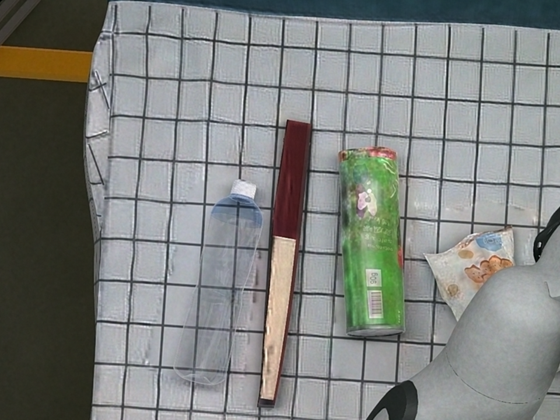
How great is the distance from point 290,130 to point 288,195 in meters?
0.076

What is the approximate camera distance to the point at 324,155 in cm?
345.5

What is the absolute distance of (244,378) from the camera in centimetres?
340.6

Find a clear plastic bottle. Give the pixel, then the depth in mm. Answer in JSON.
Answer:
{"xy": [215, 280], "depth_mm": 3368}

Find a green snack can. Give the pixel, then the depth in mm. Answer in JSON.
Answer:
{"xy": [363, 214], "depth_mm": 3378}

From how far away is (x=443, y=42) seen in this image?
11.430ft

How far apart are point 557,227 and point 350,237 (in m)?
0.456

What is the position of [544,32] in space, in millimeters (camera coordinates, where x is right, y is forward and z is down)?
(305, 3489, -205)

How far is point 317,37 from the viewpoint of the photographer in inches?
137.04

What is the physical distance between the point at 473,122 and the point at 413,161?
0.273ft

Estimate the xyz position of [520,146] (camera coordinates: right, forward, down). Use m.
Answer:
(0.275, 3.464, -0.073)

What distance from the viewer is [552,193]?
3.455 metres

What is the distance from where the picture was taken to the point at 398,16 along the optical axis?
137.36 inches

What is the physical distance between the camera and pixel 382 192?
3.381 meters

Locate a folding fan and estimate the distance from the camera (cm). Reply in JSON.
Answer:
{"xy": [291, 181], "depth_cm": 343.5}

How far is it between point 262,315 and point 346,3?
14.84 inches

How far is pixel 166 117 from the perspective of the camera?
3458mm
